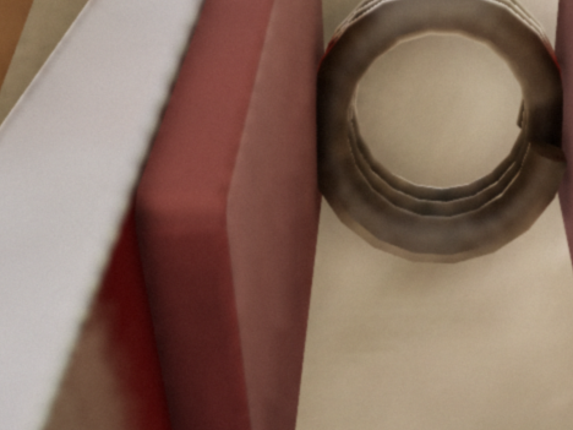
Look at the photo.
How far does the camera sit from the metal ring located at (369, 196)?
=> 72 millimeters
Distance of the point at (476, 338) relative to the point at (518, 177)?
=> 44 millimeters
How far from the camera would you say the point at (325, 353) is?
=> 114 millimeters
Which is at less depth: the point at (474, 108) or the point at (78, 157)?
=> the point at (78, 157)
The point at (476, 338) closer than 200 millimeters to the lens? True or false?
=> true
